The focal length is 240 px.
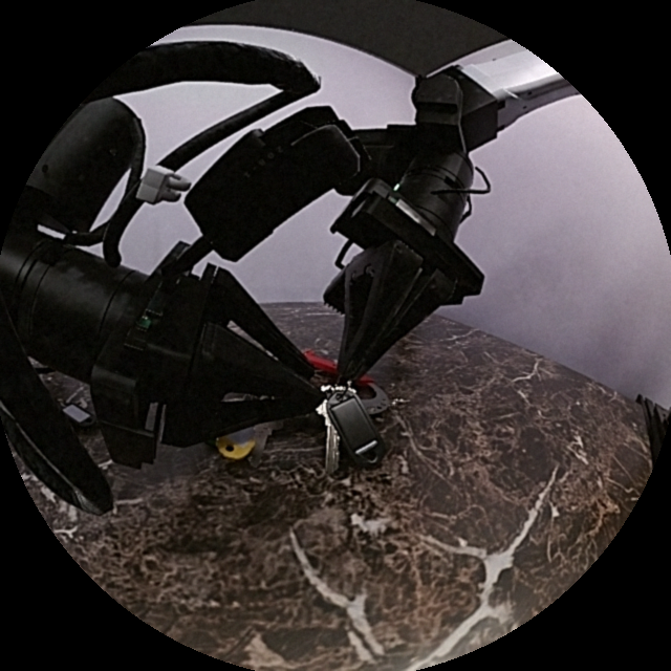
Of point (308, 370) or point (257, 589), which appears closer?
point (257, 589)

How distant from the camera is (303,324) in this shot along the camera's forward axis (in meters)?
0.400

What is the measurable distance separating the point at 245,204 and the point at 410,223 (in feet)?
0.297

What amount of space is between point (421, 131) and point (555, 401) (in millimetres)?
311

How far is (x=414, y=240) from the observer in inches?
4.47

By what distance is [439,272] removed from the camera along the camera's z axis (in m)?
0.119

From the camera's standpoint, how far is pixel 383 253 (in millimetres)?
117

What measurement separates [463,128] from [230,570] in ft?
1.031

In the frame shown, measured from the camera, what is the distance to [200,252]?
0.067m

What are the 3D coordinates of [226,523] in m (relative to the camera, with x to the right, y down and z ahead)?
(-0.050, 0.088, 0.078)

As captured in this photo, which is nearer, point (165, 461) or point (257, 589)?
point (257, 589)

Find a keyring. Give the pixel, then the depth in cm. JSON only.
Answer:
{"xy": [368, 404], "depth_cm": 17.3}

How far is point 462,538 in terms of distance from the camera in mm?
73

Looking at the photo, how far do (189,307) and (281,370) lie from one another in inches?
1.85

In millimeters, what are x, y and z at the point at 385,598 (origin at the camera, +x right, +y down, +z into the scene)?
(19, 102, 50)

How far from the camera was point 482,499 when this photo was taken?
0.094 meters

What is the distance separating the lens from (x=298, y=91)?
3.2 centimetres

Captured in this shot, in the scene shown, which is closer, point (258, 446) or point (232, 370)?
point (232, 370)
